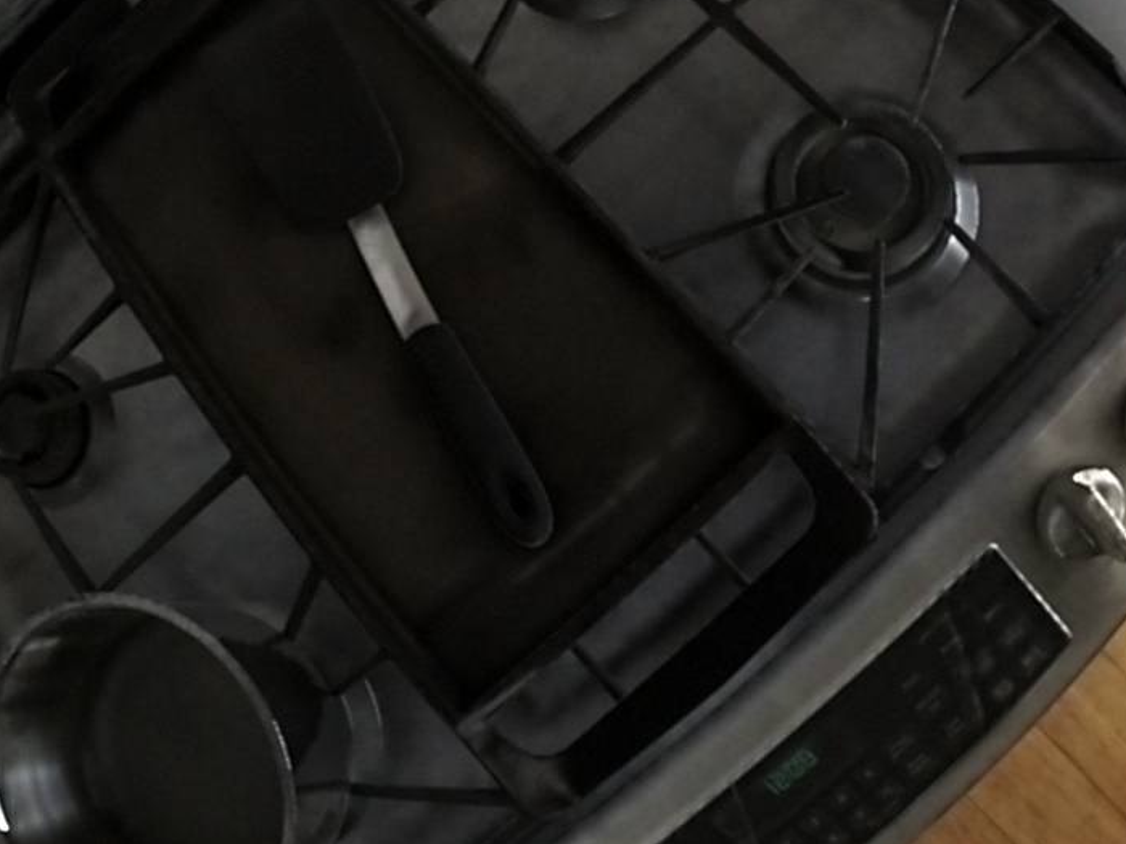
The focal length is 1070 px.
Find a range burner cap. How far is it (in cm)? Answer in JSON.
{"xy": [877, 192], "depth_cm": 56.4}
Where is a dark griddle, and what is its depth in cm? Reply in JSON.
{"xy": [502, 270], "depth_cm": 53.1}
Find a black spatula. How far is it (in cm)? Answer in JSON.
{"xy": [343, 158], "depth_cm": 53.3}
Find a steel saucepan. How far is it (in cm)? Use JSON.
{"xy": [129, 700], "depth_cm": 50.6}
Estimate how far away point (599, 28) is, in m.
0.655
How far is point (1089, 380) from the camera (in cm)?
51.2
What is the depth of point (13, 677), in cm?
43.1
